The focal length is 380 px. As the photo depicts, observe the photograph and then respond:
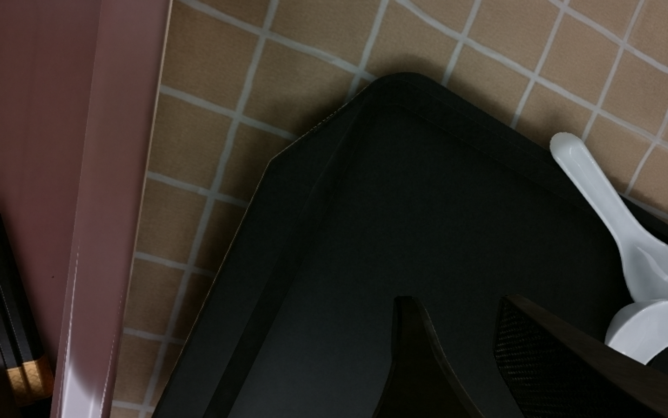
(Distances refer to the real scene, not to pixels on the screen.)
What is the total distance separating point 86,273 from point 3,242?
10.5 cm

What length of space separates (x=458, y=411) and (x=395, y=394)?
11 mm

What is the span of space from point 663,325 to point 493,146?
157 millimetres

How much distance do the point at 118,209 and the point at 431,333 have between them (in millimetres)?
80

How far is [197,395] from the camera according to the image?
0.550ft

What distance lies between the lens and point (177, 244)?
0.605 ft

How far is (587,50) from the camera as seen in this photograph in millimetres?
212

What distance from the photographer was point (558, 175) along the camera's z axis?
208 mm

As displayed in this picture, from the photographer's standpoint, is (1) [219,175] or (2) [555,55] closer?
(1) [219,175]

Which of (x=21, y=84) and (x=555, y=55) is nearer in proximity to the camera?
(x=21, y=84)

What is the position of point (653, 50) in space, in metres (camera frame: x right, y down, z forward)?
(0.186, -0.092, 0.223)

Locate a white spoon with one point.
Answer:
[644,271]

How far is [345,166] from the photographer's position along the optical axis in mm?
188

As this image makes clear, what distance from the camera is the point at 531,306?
10.6cm

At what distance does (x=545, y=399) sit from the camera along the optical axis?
0.310 ft

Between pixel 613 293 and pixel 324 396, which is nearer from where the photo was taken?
pixel 324 396

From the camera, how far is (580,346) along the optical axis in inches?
3.40

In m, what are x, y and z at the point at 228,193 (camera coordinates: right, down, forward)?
(-0.051, -0.007, 0.185)
